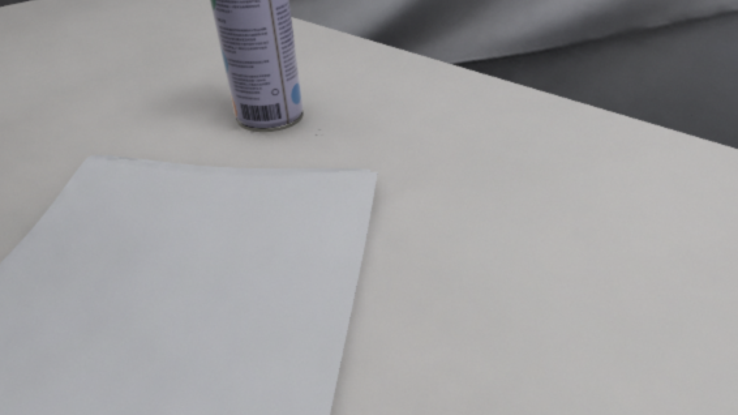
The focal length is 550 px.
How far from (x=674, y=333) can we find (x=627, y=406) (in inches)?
2.34

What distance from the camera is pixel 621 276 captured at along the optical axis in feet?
1.039

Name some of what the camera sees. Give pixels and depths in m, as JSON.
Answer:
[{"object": "spray can", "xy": [253, 85], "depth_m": 0.462}]

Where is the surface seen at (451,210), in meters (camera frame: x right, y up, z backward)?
(0.059, -0.003, -0.380)

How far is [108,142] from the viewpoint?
48.5cm

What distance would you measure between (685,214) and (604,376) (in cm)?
16.4

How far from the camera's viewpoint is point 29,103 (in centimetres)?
55.7

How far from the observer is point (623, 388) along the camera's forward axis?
254mm

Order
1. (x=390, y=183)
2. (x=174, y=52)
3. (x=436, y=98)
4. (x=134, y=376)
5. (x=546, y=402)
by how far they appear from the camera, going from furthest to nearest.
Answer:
1. (x=174, y=52)
2. (x=436, y=98)
3. (x=390, y=183)
4. (x=134, y=376)
5. (x=546, y=402)

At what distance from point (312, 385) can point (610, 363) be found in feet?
0.487

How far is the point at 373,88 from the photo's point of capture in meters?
0.558

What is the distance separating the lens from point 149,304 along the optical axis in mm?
313

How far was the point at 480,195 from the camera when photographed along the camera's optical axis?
39.4cm

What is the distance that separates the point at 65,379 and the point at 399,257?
18.4 centimetres

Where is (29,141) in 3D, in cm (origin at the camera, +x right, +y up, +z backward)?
(-28.1, 5.4, -49.3)

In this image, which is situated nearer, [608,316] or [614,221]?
[608,316]

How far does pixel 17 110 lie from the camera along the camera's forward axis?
0.546 meters

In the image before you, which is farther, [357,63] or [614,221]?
[357,63]
